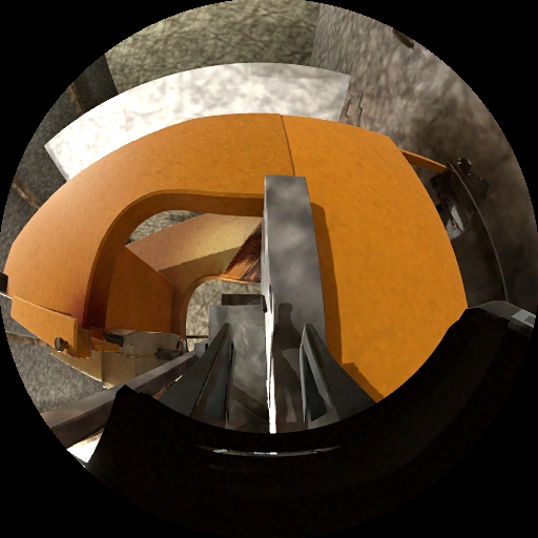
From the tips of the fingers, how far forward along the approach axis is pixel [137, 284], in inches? 8.3in
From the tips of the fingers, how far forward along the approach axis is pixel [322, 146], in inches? 12.8in
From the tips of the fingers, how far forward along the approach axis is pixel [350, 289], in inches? 3.3in
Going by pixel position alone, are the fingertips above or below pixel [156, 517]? above
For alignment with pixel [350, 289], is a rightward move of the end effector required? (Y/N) Y
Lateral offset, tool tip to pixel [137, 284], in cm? left 31.8cm
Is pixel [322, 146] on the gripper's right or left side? right
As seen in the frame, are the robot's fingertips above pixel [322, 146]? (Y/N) N
